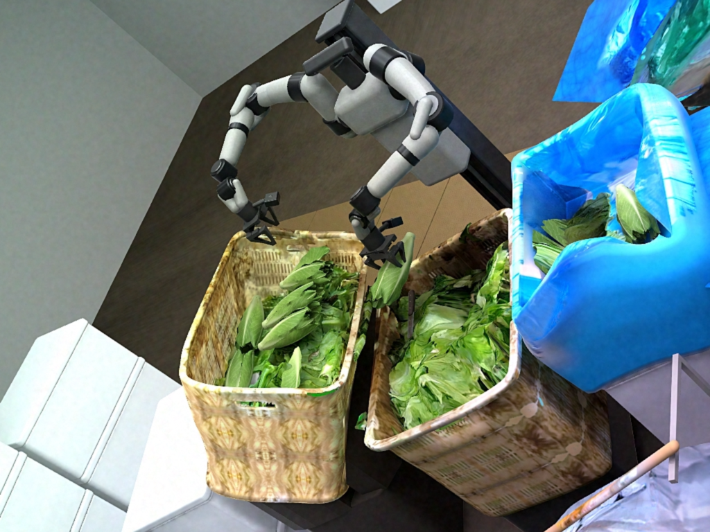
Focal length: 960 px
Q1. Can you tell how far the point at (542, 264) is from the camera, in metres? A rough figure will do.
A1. The camera is 2.4 m from the point at (542, 264).

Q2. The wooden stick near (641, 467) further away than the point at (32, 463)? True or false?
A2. false

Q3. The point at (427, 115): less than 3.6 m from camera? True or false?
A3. true

